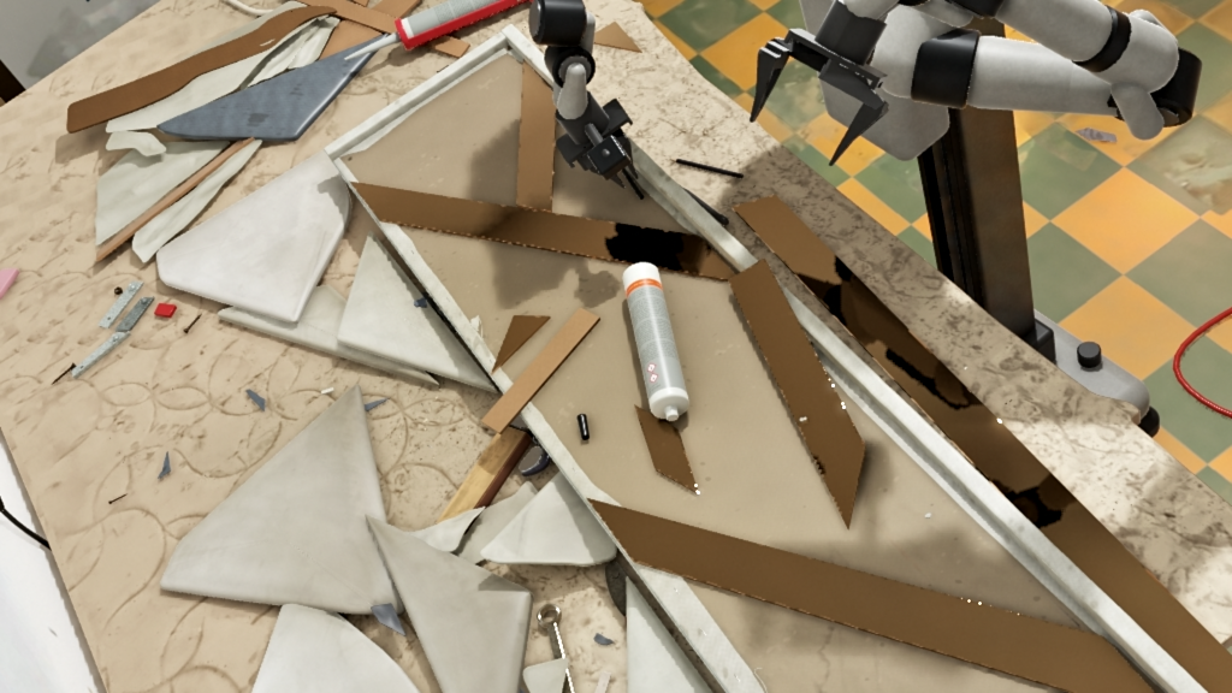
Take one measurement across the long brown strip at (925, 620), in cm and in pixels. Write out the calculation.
True size: about 58.6 cm
Opposite edges: (614, 537), (1143, 679)
Size in the image = sqrt((1143 - 614)^2 + (679 - 537)^2) = 548 px
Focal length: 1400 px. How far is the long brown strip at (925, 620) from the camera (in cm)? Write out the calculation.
Depth = focal length * true size / size in the image = 1400 * 58.6 / 548 = 149.7 cm
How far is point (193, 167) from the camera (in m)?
2.397
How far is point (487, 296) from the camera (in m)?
1.924
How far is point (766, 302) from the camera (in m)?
1.742
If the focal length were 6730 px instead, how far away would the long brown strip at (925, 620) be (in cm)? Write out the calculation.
Depth = focal length * true size / size in the image = 6730 * 58.6 / 548 = 719.7 cm
